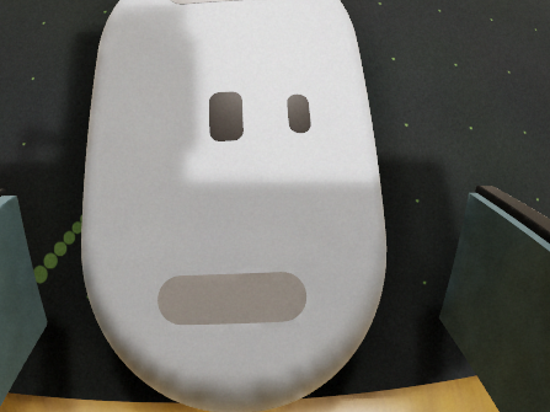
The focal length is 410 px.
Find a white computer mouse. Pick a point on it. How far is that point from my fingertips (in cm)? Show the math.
Where the fingertips would meet: at (244, 263), depth: about 7.3 cm
White computer mouse: at (247, 49), depth: about 7.3 cm
Forward = object depth - fingertip depth = 7.3 - 7.3 = 0.0 cm
Right of the fingertips: about 0.1 cm
Down from the fingertips: about -4.1 cm
Total distance = sqrt(forward^2 + right^2 + down^2) = sqrt(0.0^2 + 0.1^2 + (-4.1)^2) = 4.1 cm
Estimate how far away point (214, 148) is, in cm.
7.0
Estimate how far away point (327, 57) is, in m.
0.073
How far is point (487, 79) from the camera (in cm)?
9.9
